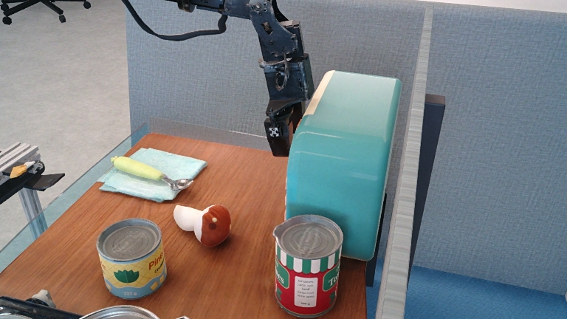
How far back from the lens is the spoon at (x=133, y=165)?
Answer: around 705 millimetres
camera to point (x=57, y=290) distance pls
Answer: around 536 millimetres
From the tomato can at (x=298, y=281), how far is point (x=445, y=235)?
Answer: around 427 millimetres
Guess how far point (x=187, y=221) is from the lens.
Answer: around 605 millimetres
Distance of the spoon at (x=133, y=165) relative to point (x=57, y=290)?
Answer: around 216 millimetres
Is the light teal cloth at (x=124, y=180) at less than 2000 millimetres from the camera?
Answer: yes
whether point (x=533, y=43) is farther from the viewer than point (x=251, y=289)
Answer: yes
